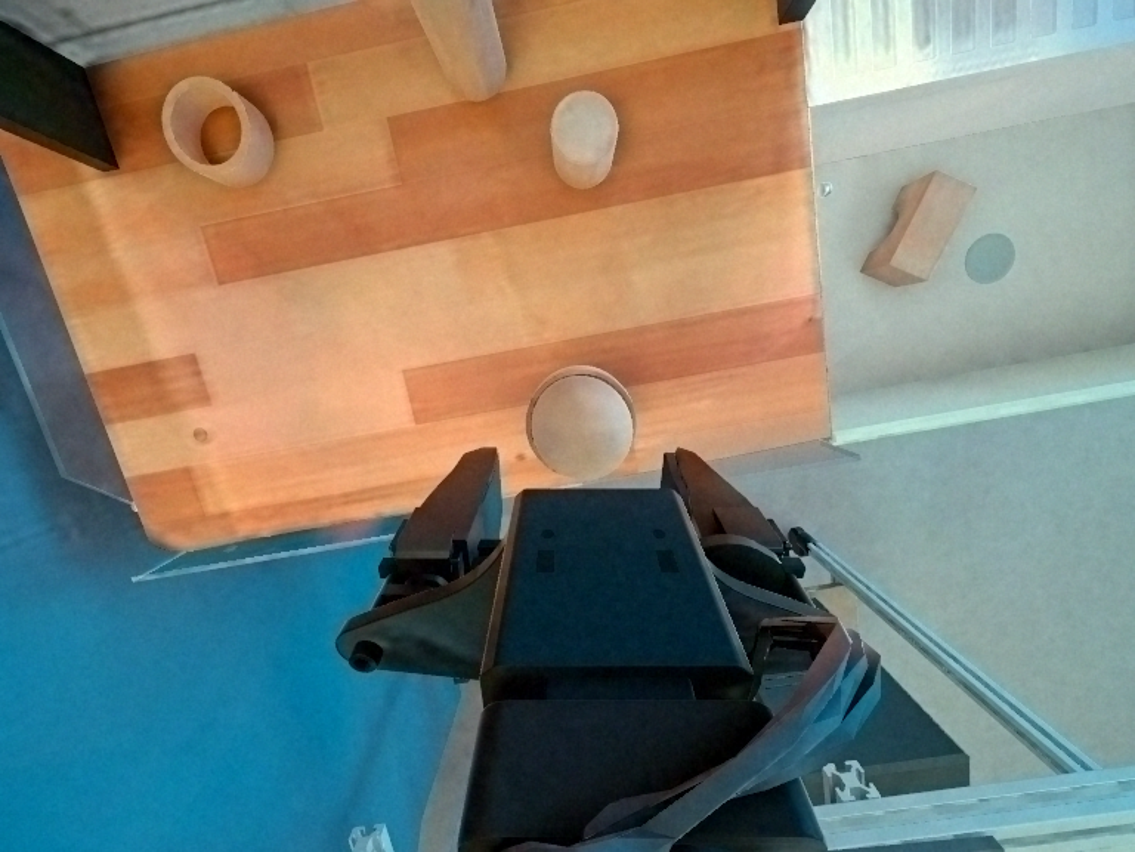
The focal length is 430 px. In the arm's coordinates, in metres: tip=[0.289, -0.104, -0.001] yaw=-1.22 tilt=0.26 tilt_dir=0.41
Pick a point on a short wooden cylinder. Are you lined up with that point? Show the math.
Short wooden cylinder: pixel (580, 122)
Where the gripper would land: (581, 462)
Gap right in the image ≈ 0.000 m
Gap up in the image ≈ 0.135 m
Image right, in the arm's axes = (cos(yaw), sin(yaw)) = (cos(-1.22), sin(-1.22)) = (0.344, -0.939)
Image up, in the arm's axes = (-sin(yaw), cos(yaw)) = (0.939, 0.344)
Move = gap right × image right + gap up × image up = 0.000 × (0.344, -0.939) + 0.135 × (0.939, 0.344) = (0.127, 0.046) m
Target = tip + move = (0.289, -0.104) + (0.127, 0.046) = (0.416, -0.058) m
Length of the move = √(0.127² + 0.046²) = 0.135 m
Lined up (within 0.02 m)? 0.135 ≥ 0.02, so no
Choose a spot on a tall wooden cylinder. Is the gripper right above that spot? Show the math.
Tall wooden cylinder: pixel (484, 68)
Where the gripper would land: (581, 462)
Gap right in the image ≈ -0.042 m
Gap up in the image ≈ 0.160 m
Image right, in the arm's axes = (cos(yaw), sin(yaw)) = (cos(-1.22), sin(-1.22)) = (0.344, -0.939)
Image up, in the arm's axes = (-sin(yaw), cos(yaw)) = (0.939, 0.344)
Move = gap right × image right + gap up × image up = -0.042 × (0.344, -0.939) + 0.160 × (0.939, 0.344) = (0.136, 0.094) m
Target = tip + move = (0.289, -0.104) + (0.136, 0.094) = (0.425, -0.010) m
Length of the move = √(0.136² + 0.094²) = 0.165 m
Lined up (within 0.02 m)? 0.165 ≥ 0.02, so no
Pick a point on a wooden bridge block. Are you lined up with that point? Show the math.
Wooden bridge block: pixel (927, 232)
Where the gripper would land: (581, 462)
Gap right in the image ≈ 0.221 m
Gap up in the image ≈ 0.114 m
Image right, in the arm's axes = (cos(yaw), sin(yaw)) = (cos(-1.22), sin(-1.22)) = (0.344, -0.939)
Image up, in the arm's axes = (-sin(yaw), cos(yaw)) = (0.939, 0.344)
Move = gap right × image right + gap up × image up = 0.221 × (0.344, -0.939) + 0.114 × (0.939, 0.344) = (0.183, -0.168) m
Target = tip + move = (0.289, -0.104) + (0.183, -0.168) = (0.472, -0.272) m
Length of the move = √(0.183² + (-0.168)²) = 0.248 m
Lined up (within 0.02 m)? 0.248 ≥ 0.02, so no
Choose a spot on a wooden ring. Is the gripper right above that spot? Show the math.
Wooden ring: pixel (178, 123)
Where the gripper would land: (581, 462)
Gap right in the image ≈ -0.186 m
Gap up in the image ≈ 0.144 m
Image right, in the arm's axes = (cos(yaw), sin(yaw)) = (cos(-1.22), sin(-1.22)) = (0.344, -0.939)
Image up, in the arm's axes = (-sin(yaw), cos(yaw)) = (0.939, 0.344)
Move = gap right × image right + gap up × image up = -0.186 × (0.344, -0.939) + 0.144 × (0.939, 0.344) = (0.071, 0.224) m
Target = tip + move = (0.289, -0.104) + (0.071, 0.224) = (0.360, 0.120) m
Length of the move = √(0.071² + 0.224²) = 0.235 m
Lined up (within 0.02 m)? 0.235 ≥ 0.02, so no
